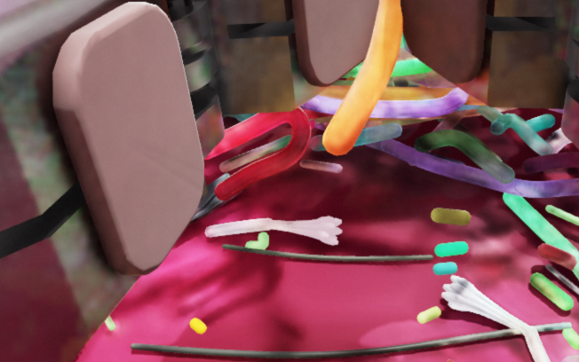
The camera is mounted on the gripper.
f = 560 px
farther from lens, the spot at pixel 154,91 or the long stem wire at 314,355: the long stem wire at 314,355
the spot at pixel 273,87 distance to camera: 107mm
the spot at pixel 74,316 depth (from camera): 63mm
